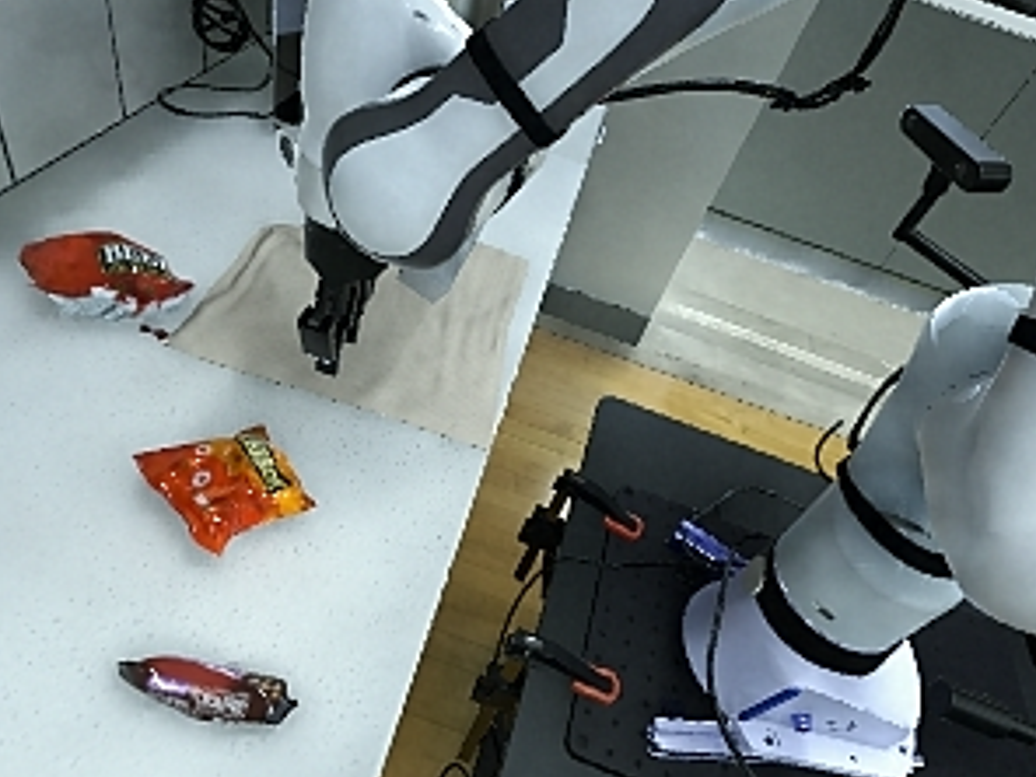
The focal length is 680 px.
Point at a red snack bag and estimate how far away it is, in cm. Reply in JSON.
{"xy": [117, 271], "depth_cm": 66.1}
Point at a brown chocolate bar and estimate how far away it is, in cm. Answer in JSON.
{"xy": [271, 698], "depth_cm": 47.1}
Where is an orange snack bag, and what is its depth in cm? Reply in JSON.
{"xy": [229, 484], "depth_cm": 55.1}
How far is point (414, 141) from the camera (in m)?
0.355
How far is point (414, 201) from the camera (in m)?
0.368
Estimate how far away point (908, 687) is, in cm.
57.0
